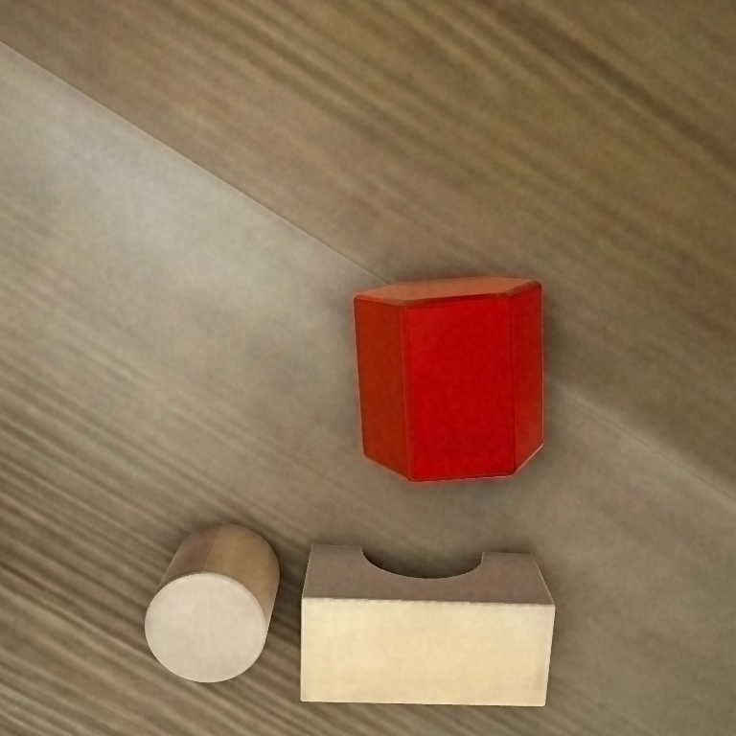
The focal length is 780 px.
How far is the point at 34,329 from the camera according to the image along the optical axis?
0.199 metres

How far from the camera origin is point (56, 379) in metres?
0.202

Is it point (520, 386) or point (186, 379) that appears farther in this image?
point (186, 379)

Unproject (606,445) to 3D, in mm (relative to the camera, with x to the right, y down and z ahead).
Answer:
(63, 20, 205)

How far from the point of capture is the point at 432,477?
16.7 centimetres

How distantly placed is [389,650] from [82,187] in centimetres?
13.5

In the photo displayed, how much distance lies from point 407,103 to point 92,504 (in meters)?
0.132

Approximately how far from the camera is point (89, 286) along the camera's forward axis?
7.73 inches

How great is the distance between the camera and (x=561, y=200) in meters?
0.191

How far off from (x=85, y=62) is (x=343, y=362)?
9.5cm

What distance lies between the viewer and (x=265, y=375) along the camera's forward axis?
0.201m

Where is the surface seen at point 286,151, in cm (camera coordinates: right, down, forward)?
(-2.0, -5.2, 18.9)

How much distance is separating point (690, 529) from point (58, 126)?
0.192 m

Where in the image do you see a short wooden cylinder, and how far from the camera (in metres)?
[227,586], 0.183 metres

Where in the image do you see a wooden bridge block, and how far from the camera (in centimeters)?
(486, 607), 18.6 centimeters

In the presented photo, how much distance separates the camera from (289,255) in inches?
7.66

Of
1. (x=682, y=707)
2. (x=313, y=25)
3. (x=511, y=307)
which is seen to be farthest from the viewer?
(x=682, y=707)

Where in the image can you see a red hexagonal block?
(447, 421)

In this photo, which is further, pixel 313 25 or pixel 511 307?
pixel 313 25

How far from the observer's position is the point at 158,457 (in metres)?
0.206
